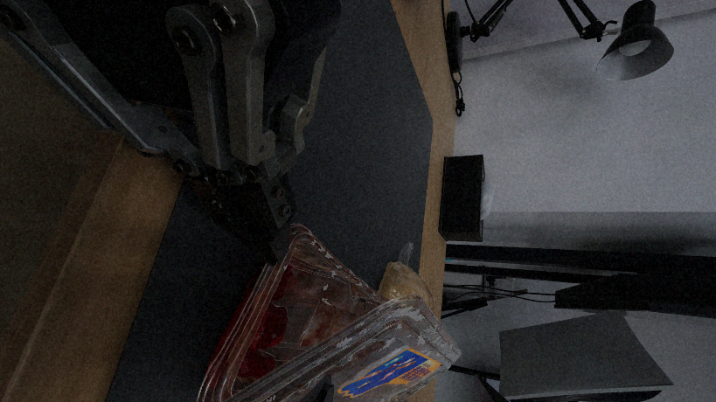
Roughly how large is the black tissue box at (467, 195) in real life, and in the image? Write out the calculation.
Physical size ≈ 21.5 cm
Opposite edges: (464, 241), (471, 155)
Apparent size = √((471 − 464)² + (241 − 155)²) = 86 px
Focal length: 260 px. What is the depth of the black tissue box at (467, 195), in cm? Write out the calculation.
Depth = focal length × physical size ÷ apparent size = 260 × 21.5 ÷ 86 = 65.0 cm
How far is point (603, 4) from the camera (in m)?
0.733
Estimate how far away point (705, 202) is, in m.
0.572
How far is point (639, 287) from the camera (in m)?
0.612
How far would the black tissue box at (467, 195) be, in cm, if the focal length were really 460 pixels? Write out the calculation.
Depth = focal length × physical size ÷ apparent size = 460 × 21.5 ÷ 86 = 115.0 cm
